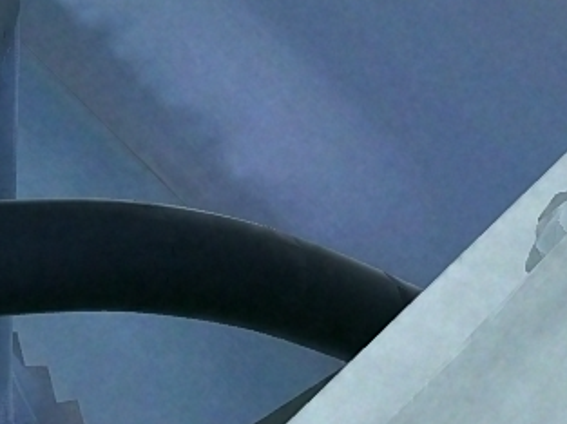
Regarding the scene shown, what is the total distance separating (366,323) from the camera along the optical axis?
22.55 inches

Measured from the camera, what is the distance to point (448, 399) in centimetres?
37.0

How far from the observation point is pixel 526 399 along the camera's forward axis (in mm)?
360

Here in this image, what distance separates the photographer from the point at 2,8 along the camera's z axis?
1.606 ft

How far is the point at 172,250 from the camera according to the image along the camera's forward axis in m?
0.52

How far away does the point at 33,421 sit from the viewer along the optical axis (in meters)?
0.62

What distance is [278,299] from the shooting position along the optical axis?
545 millimetres

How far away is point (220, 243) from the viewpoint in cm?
52.9

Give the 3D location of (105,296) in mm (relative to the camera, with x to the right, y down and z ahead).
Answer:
(-24, 11, 511)

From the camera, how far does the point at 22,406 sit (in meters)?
0.62

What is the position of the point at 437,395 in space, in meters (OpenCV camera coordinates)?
(0.015, 0.018, 0.373)

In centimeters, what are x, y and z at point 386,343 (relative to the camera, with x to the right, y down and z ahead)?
(1.2, 1.5, 45.3)
